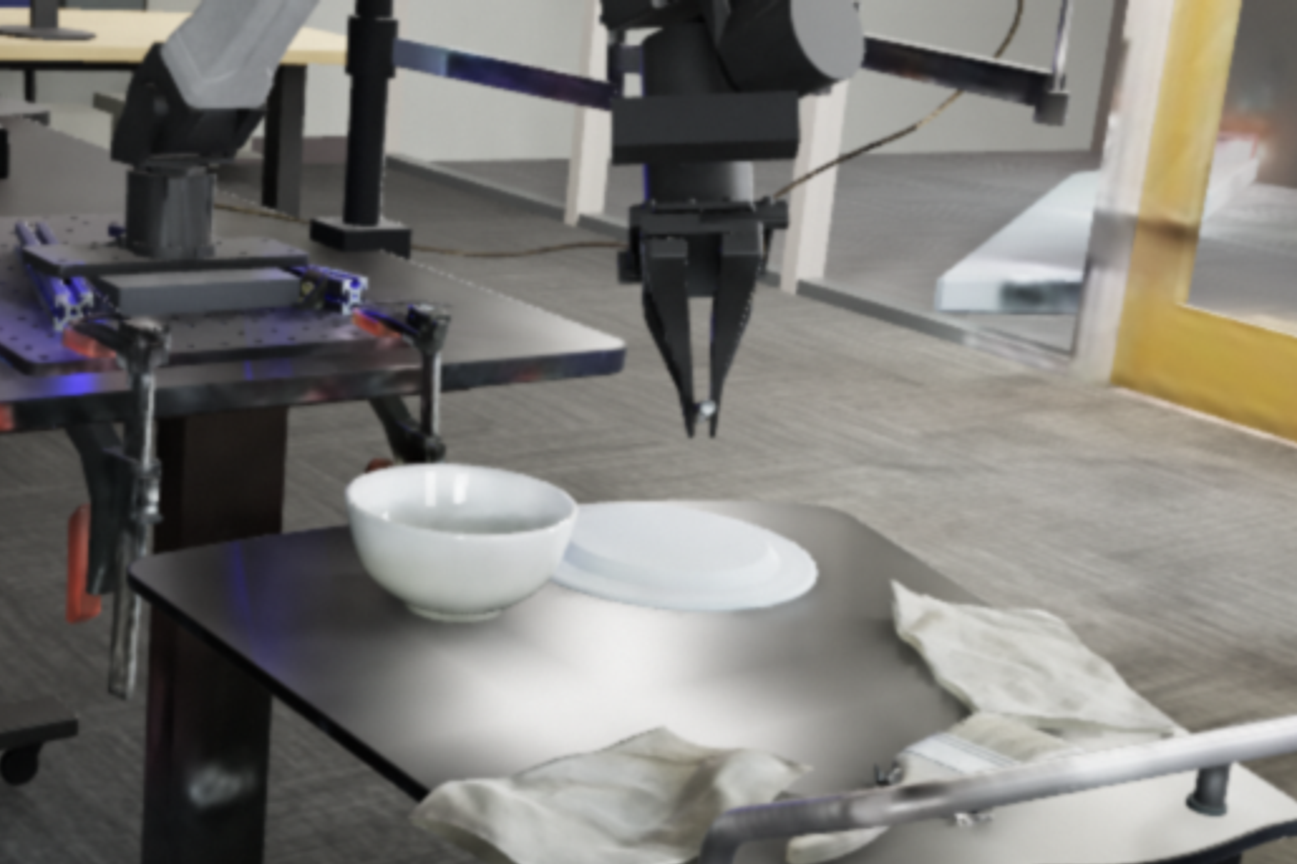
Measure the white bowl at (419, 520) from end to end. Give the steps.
Real size ≈ 12.0 cm
Edge pixels: (352, 542), (568, 542)
Size in the image = 568 − 352 = 216 px
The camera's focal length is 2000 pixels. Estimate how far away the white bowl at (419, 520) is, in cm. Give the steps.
Depth = focal length × real size / size in the image = 2000 × 12.0 / 216 = 111.1 cm
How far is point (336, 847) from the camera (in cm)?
232.7
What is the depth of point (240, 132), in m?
1.401
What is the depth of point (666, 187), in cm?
103.3
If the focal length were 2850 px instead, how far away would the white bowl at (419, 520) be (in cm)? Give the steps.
Depth = focal length × real size / size in the image = 2850 × 12.0 / 216 = 158.3 cm
